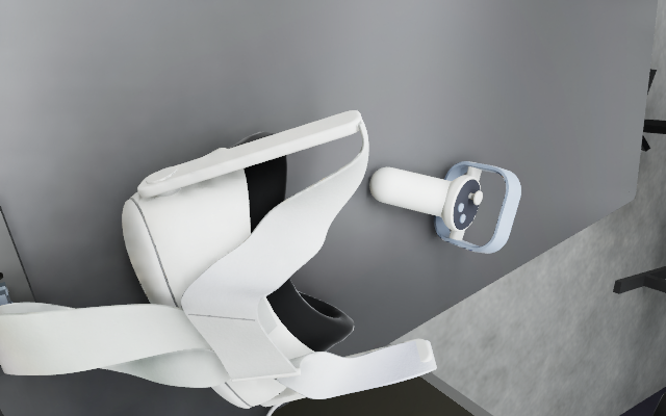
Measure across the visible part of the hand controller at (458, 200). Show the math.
Actual size ≈ 13.9 cm
Opposite edges: (372, 176), (514, 217)
Apparent size = √((514 - 372)² + (217 - 176)²) = 148 px
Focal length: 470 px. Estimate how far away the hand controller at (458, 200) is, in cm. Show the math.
Distance = focal length × actual size / apparent size = 470 × 13.9 / 148 = 44.1 cm
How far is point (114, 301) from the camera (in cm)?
32.7
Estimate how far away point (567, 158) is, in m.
0.616
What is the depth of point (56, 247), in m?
0.298
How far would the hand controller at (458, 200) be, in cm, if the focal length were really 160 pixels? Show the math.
Distance = focal length × actual size / apparent size = 160 × 13.9 / 148 = 15.0 cm
